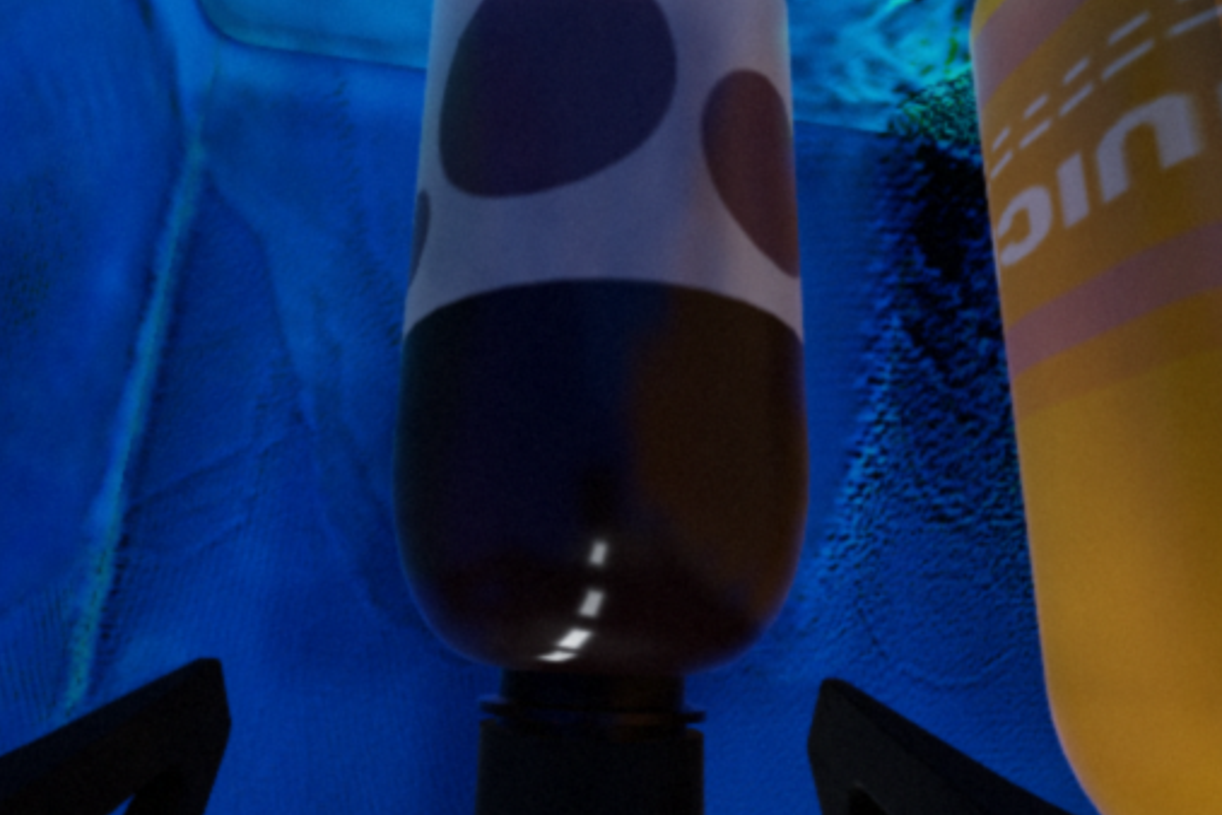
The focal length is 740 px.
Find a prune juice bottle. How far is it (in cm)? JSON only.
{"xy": [574, 244], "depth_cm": 9.4}
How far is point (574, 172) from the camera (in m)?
0.10
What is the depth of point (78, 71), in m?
0.15
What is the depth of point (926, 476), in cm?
21.9
